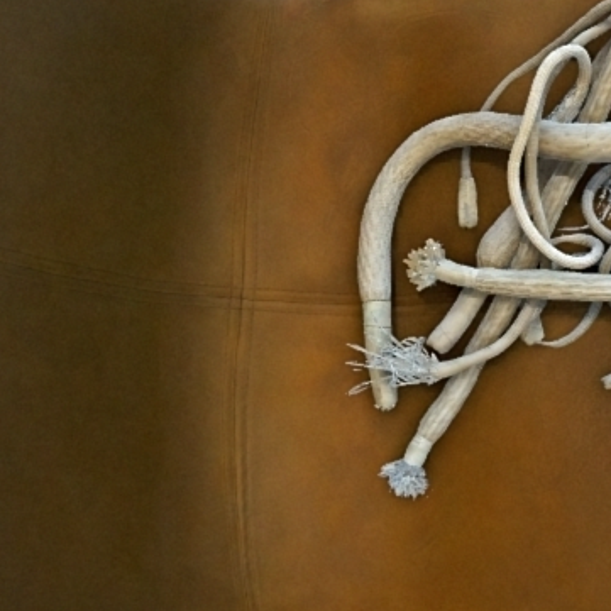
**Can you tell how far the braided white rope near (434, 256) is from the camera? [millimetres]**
294

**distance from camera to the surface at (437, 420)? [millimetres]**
311

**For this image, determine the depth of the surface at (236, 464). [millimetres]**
321

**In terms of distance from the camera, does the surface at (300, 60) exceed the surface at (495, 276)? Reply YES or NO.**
YES

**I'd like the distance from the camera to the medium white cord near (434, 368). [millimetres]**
305

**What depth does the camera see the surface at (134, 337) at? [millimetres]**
289

